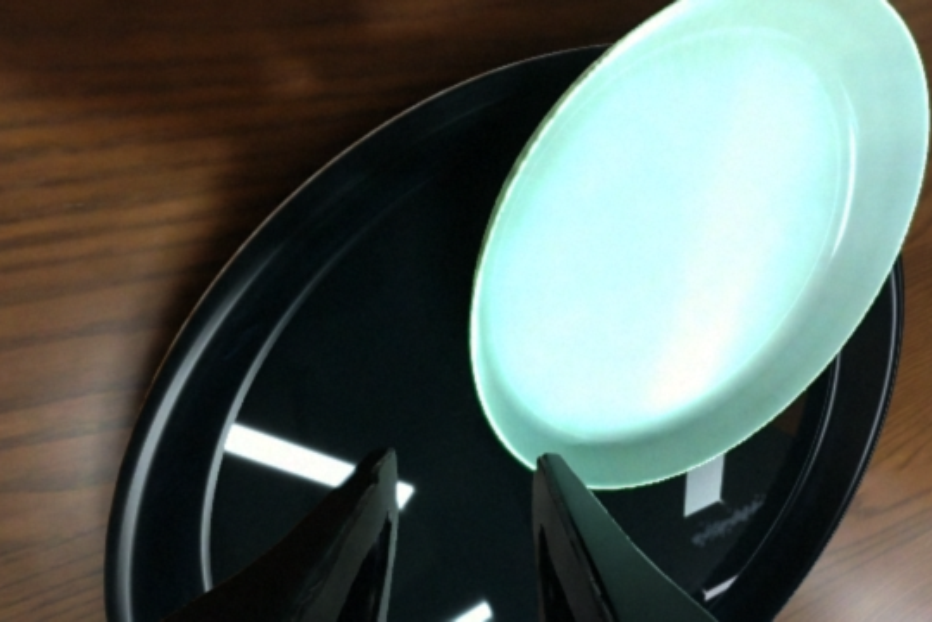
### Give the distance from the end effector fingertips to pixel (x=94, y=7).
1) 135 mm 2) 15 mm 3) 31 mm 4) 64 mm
1

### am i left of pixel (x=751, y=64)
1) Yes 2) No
1

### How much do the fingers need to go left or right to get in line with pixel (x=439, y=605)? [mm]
16 mm left

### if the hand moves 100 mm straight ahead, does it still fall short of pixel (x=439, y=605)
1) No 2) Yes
1

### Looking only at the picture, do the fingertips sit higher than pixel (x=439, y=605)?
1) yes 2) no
1

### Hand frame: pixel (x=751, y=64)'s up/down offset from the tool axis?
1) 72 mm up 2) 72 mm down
1

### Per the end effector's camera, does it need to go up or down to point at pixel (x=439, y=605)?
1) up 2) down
2

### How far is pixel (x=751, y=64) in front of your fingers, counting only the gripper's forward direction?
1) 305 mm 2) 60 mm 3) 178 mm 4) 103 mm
4

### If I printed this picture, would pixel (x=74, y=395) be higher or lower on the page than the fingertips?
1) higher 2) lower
1

